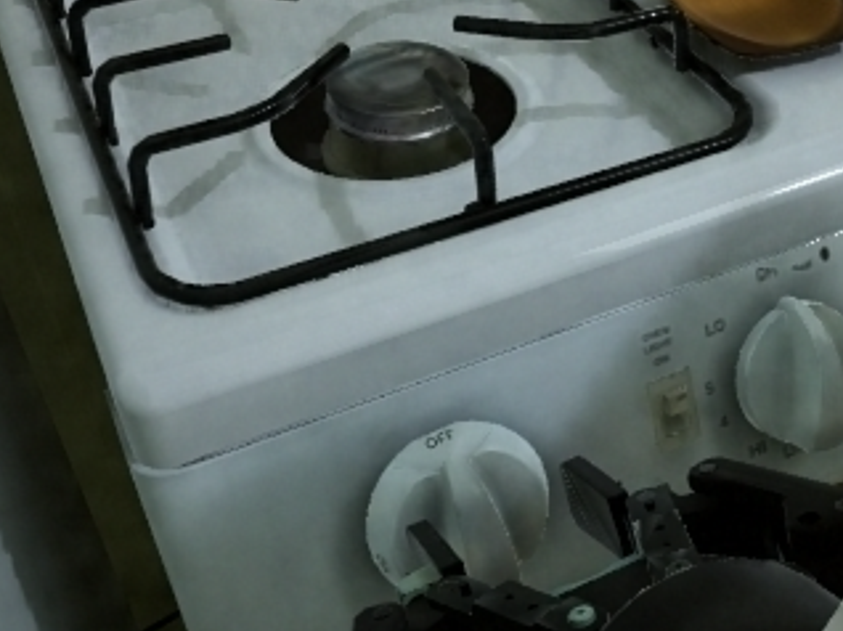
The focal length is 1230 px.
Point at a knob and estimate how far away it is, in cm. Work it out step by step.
Position in the image: (804, 406)
Endpoints: (792, 442), (804, 299)
Apparent size = √((804 − 792)² + (442 − 299)²) = 144 px
Physical size ≈ 5.1 cm
Depth = focal length × physical size ÷ apparent size = 1230 × 5.1 ÷ 144 = 43.6 cm
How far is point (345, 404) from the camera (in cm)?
38.4
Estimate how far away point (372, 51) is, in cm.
51.9
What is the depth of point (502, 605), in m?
0.295
